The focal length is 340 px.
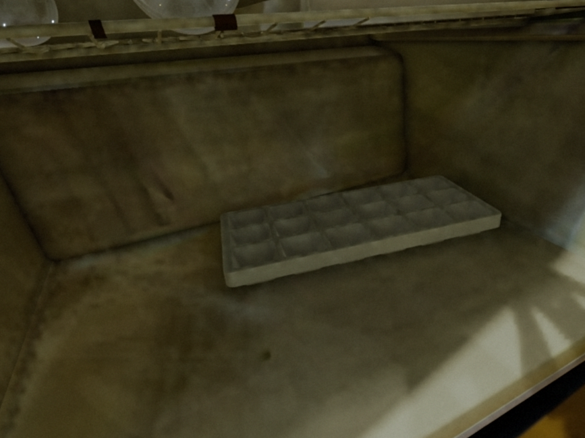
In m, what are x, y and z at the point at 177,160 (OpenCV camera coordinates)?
(-0.110, -0.057, 0.364)

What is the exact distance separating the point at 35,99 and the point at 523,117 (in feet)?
1.333

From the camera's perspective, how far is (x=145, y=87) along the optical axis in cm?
33.9

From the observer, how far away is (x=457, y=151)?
0.362m

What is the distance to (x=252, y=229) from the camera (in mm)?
330

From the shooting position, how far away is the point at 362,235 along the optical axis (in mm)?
305

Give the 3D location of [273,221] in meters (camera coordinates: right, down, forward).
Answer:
(-0.015, 0.003, 0.332)

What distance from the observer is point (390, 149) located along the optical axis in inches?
17.38

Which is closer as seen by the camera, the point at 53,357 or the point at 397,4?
the point at 397,4

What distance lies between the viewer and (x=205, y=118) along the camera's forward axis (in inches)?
14.23

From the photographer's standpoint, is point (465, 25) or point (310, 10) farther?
point (465, 25)

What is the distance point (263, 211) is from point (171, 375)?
183 mm

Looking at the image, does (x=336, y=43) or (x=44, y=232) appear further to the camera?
(x=336, y=43)

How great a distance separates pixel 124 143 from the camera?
34.6 cm

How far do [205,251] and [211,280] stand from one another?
1.95 inches

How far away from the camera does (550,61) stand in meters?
0.251

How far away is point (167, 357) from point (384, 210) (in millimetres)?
231
